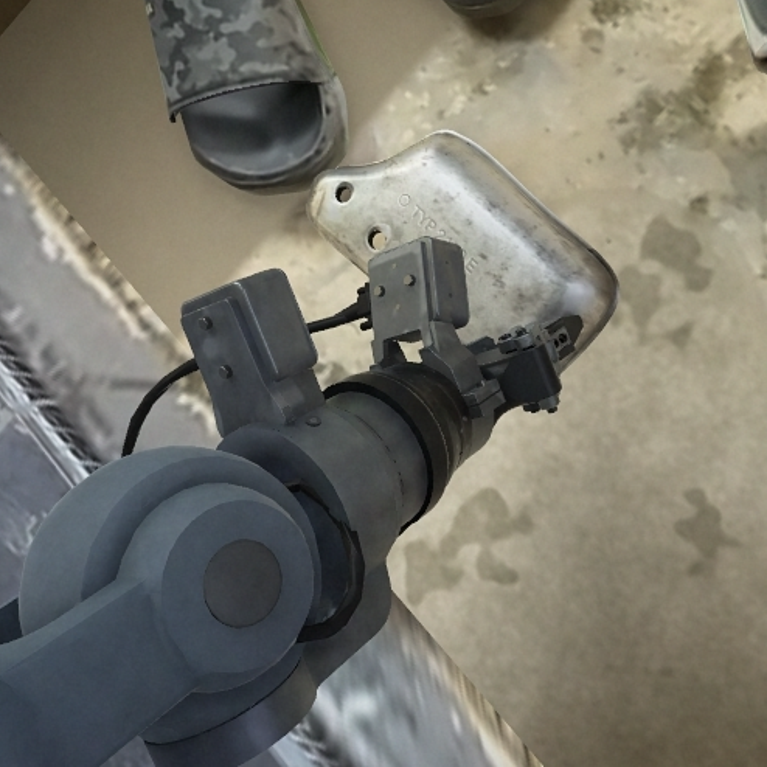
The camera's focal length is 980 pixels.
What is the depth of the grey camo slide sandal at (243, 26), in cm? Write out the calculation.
Physical span ≈ 10.3 cm
Endpoints: (153, 46), (307, 13)
Span in pixels = √((307 − 153)² + (46 − 13)²) = 157 px
Distance from the camera = focal length × physical span / span in pixels = 980 × 10.3 / 157 = 64.3 cm
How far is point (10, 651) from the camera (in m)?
0.271
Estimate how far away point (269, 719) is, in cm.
32.1
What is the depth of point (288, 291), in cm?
38.0
